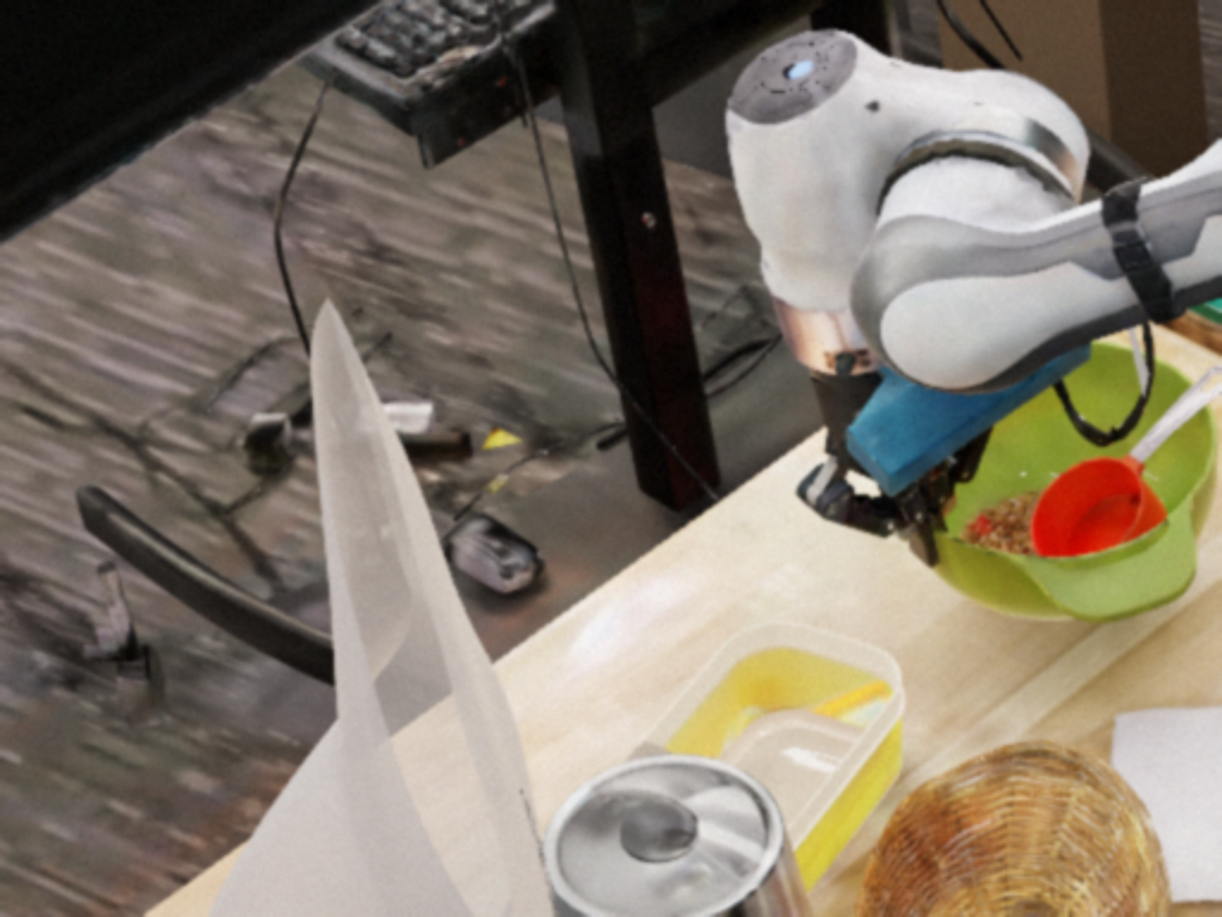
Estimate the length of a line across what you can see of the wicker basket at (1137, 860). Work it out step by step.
Physical size ≈ 14.2 cm
Edges: (886, 828), (1154, 828)
Apparent size = 1154 - 886 = 268 px
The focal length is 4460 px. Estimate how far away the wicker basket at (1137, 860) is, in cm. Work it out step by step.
Depth = focal length × physical size / apparent size = 4460 × 14.2 / 268 = 236.3 cm
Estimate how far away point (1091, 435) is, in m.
2.48
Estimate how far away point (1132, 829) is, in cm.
236.0
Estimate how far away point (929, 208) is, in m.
2.21
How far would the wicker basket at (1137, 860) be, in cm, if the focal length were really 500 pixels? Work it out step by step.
Depth = focal length × physical size / apparent size = 500 × 14.2 / 268 = 26.5 cm
